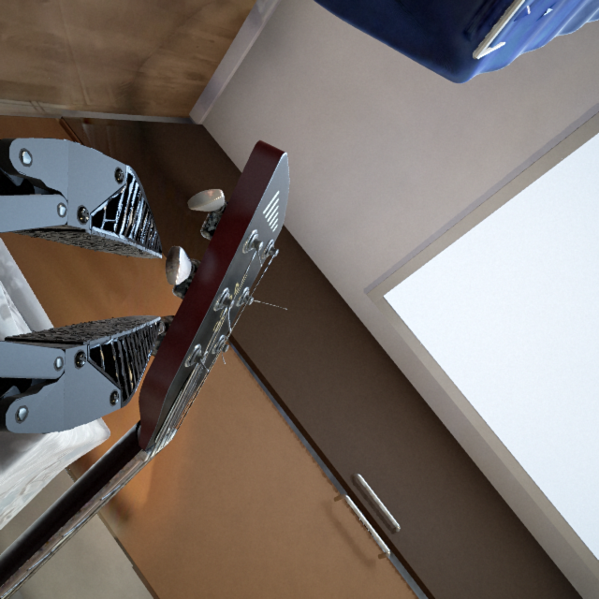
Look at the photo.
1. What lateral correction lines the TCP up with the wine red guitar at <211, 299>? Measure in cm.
1.8 to the right
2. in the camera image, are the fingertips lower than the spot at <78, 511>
no
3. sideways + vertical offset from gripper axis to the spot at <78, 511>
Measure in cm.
6.7 to the left, 13.0 down
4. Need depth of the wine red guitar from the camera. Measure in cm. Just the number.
22.6
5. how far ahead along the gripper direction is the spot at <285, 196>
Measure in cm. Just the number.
7.0
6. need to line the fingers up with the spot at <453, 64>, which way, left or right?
right
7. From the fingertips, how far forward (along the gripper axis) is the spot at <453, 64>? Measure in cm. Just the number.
31.1
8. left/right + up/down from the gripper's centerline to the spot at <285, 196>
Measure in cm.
5.1 to the right, 5.5 up
